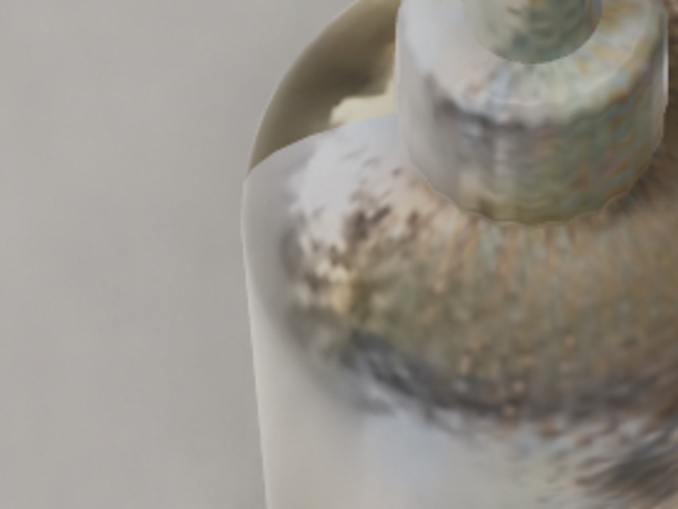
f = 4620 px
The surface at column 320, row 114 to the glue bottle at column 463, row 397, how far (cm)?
3.3 cm
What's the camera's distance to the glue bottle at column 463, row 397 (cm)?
46.2 cm
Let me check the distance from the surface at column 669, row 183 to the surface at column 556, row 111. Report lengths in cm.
2.6 cm
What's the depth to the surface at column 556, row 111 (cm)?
44.0 cm
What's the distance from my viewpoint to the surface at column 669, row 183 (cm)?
46.2 cm
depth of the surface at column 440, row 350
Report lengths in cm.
46.1 cm
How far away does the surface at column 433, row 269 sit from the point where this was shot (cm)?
46.0 cm
